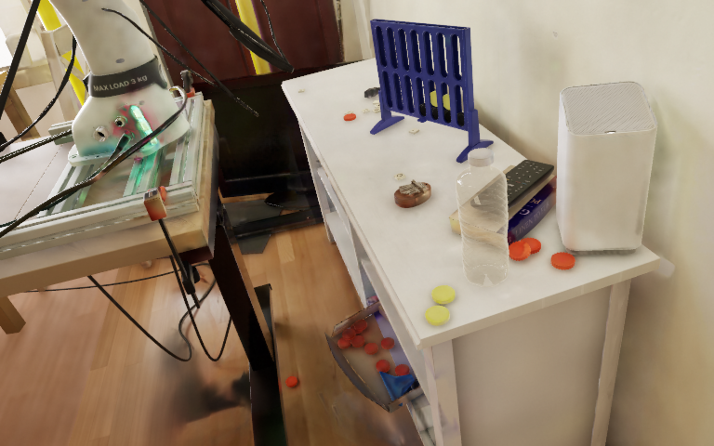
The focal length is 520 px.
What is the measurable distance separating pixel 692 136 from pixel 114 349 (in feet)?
5.449

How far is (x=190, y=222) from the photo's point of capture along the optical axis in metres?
0.808

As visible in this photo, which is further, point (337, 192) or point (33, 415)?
point (33, 415)

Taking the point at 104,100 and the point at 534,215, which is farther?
the point at 104,100

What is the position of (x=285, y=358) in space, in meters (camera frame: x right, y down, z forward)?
(-0.208, 0.395, 1.519)

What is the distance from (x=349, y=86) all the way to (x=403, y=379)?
2.775 ft

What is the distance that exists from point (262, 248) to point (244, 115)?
53.6cm

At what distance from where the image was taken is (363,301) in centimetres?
147.6

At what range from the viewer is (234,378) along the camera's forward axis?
4.880 ft

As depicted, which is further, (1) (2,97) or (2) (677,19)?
(1) (2,97)

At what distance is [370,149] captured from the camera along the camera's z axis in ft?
3.783

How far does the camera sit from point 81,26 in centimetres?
83.6

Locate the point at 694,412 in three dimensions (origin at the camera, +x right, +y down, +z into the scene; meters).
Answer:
(0.506, 0.283, 0.777)

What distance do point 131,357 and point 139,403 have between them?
20.8 centimetres

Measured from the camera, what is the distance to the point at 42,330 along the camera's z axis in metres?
1.822

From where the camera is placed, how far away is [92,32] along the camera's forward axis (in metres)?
0.841

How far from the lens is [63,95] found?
1645 millimetres
